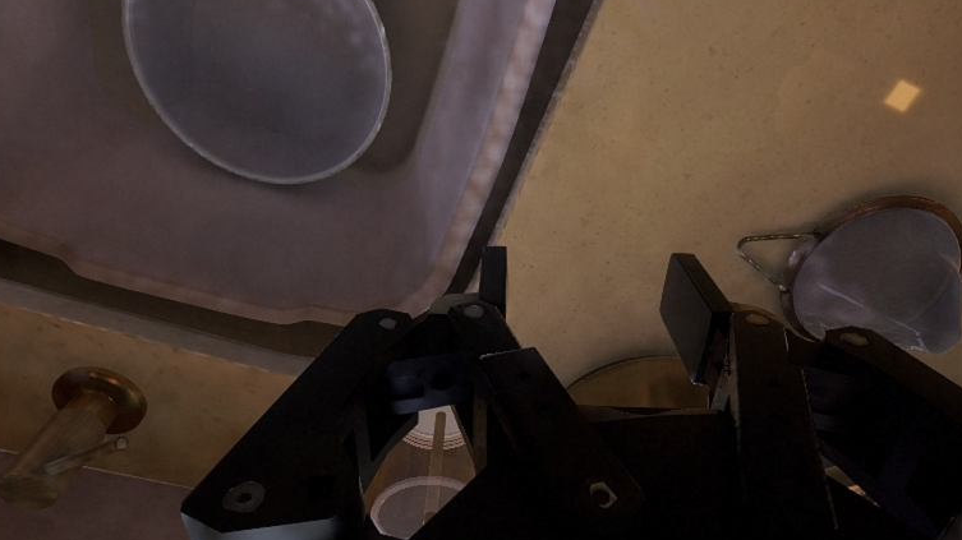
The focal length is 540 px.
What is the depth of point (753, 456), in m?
0.080
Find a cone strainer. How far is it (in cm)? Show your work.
Position in the image: (908, 282)
Opposite edges: (913, 195), (941, 352)
Size in pixels = sqrt((941 - 913)^2 + (352 - 195)^2) = 159 px
Real size: about 8.4 cm
Depth = focal length * real size / size in pixels = 540 * 8.4 / 159 = 28.5 cm
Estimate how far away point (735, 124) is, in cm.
26.8
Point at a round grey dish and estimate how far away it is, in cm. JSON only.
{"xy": [286, 65], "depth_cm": 38.1}
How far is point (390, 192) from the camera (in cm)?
45.5
